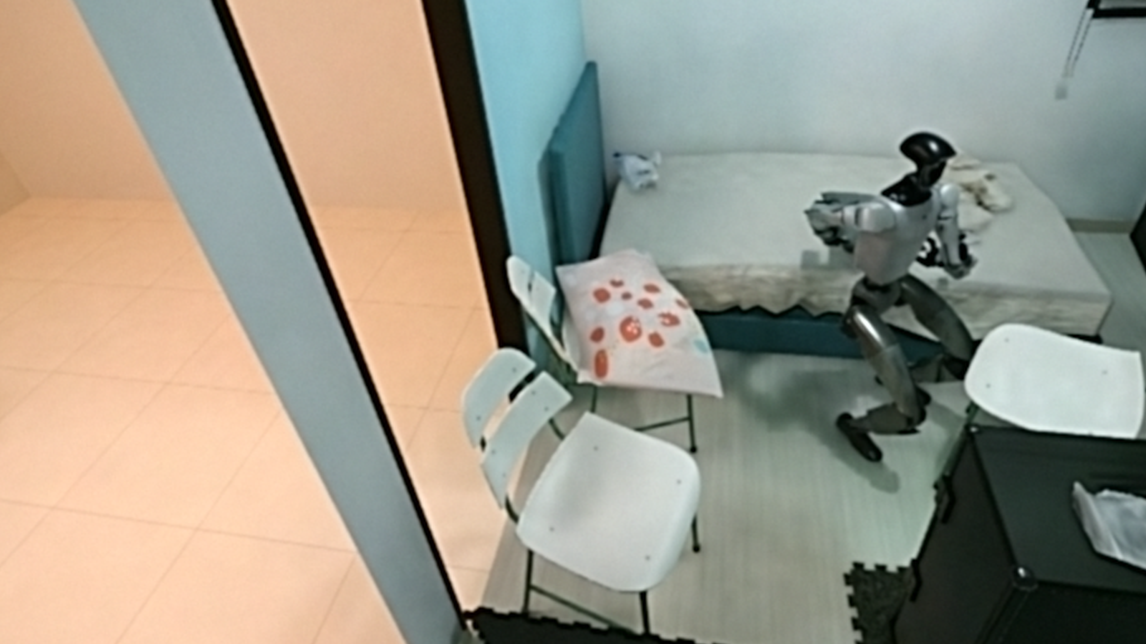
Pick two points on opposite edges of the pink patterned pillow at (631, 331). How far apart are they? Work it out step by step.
Physical size ~ 39.7 cm
Edge pixels: (578, 342), (696, 318)
Size in the image = sqrt((696 - 578)**2 + (342 - 318)**2) = 120 px
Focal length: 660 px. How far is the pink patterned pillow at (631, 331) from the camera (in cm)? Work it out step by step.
Depth = focal length * physical size / size in the image = 660 * 39.7 / 120 = 218.4 cm
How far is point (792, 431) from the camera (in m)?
2.385
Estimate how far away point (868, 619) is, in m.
1.839
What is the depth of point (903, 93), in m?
2.957
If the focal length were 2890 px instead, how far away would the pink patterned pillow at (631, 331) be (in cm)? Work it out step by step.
Depth = focal length * physical size / size in the image = 2890 * 39.7 / 120 = 956.1 cm
